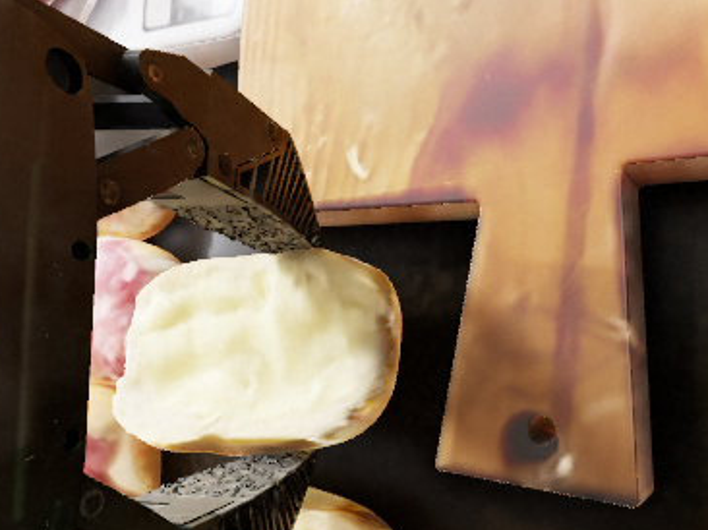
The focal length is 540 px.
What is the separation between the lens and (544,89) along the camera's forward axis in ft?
0.502

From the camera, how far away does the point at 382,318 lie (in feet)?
0.559

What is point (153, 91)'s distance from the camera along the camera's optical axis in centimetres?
12.0

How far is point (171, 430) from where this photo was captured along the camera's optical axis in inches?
7.84

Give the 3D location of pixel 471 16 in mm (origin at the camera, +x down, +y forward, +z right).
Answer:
(-76, 175, 39)

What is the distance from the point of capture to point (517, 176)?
0.507ft

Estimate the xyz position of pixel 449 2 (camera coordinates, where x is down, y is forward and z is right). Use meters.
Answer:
(-0.082, 0.181, 0.033)

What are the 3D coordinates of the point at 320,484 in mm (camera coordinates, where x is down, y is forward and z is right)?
(90, 218, -12)

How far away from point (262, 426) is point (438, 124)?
111 millimetres

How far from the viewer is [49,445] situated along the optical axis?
0.252 ft

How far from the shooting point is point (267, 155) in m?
0.157

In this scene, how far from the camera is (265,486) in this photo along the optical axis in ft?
0.496

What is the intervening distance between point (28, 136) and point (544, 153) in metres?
0.117

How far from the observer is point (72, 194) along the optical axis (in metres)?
0.083

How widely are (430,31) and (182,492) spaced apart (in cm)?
15.5
